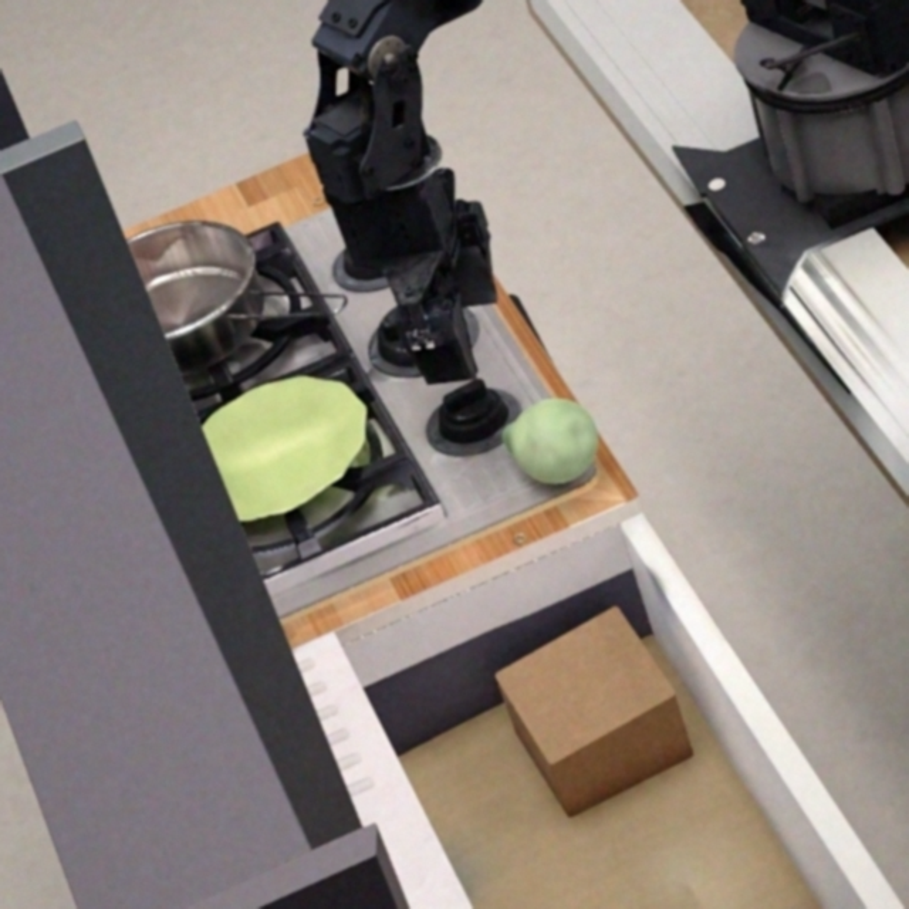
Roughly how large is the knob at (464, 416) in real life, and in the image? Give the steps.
Real span ≈ 3.5 cm
Opposite edges: (439, 430), (501, 397)
Span in the image = √((501 − 439)² + (430 − 397)²) = 70 px
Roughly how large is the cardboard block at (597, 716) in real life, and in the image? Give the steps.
Real span ≈ 8.1 cm
Opposite edges: (554, 640), (636, 785)
Span in the image = √((636 − 554)² + (785 − 640)²) = 167 px
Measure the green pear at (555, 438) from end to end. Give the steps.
Real span ≈ 4.1 cm
Opposite edges: (522, 468), (587, 412)
Span in the image = √((587 − 522)² + (468 − 412)²) = 86 px
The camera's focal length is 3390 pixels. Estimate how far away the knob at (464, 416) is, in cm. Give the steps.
Distance from the camera = focal length × real span ÷ span in the image = 3390 × 3.5 ÷ 70 = 169.5 cm
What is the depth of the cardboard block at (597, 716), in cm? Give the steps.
Distance from the camera = focal length × real span ÷ span in the image = 3390 × 8.1 ÷ 167 = 164.4 cm
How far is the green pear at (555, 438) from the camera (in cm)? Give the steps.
Distance from the camera = focal length × real span ÷ span in the image = 3390 × 4.1 ÷ 86 = 161.6 cm
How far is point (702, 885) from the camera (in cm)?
155.9
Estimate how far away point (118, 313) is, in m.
1.071
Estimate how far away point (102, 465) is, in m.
0.908
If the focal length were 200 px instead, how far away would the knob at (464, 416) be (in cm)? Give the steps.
Distance from the camera = focal length × real span ÷ span in the image = 200 × 3.5 ÷ 70 = 10.0 cm
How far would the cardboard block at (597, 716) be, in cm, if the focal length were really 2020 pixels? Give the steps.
Distance from the camera = focal length × real span ÷ span in the image = 2020 × 8.1 ÷ 167 = 98.0 cm
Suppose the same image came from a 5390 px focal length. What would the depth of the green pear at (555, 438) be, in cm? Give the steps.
Distance from the camera = focal length × real span ÷ span in the image = 5390 × 4.1 ÷ 86 = 257.0 cm
